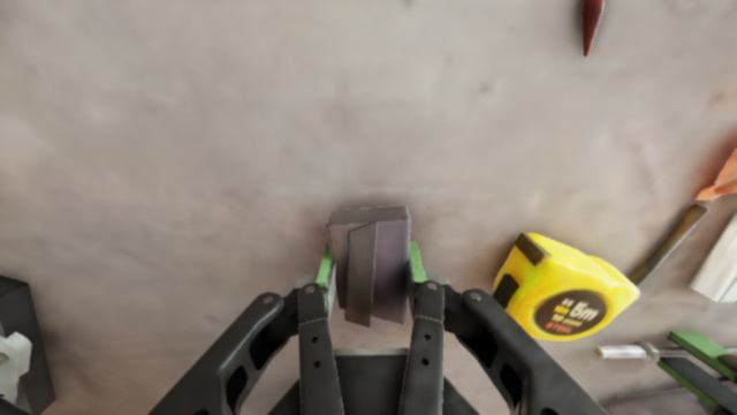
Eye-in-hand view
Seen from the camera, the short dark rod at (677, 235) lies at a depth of 15.4 cm.
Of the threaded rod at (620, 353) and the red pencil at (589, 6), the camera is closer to the red pencil.
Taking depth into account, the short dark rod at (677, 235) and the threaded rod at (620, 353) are 11.9 cm apart.
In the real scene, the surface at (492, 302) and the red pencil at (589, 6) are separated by 14.1 cm, point to point.
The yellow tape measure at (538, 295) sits 14.3 cm from the camera.
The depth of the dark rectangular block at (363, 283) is 13.6 cm.
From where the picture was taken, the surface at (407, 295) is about 14.2 cm away.
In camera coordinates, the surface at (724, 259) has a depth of 15.8 cm.
